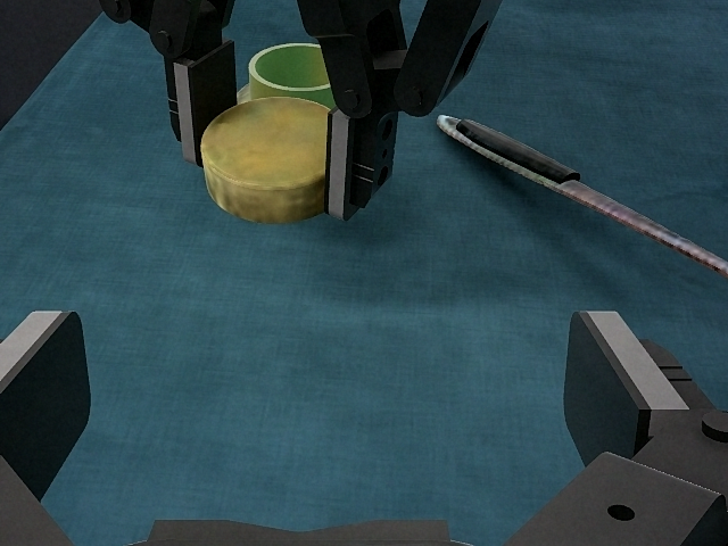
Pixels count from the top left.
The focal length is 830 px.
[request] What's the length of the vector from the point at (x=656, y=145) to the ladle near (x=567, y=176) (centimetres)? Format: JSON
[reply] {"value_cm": 8.7}
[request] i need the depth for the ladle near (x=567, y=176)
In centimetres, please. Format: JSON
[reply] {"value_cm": 34.3}
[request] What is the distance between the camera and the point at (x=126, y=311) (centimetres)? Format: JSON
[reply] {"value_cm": 30.3}
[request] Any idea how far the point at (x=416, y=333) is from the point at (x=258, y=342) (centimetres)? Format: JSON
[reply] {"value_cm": 5.6}
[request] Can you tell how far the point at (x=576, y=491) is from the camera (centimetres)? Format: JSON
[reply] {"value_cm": 8.1}
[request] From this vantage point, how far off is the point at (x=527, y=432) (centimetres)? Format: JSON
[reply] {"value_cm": 26.6}
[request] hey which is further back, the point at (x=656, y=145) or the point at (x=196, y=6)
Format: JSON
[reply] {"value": "point at (x=656, y=145)"}
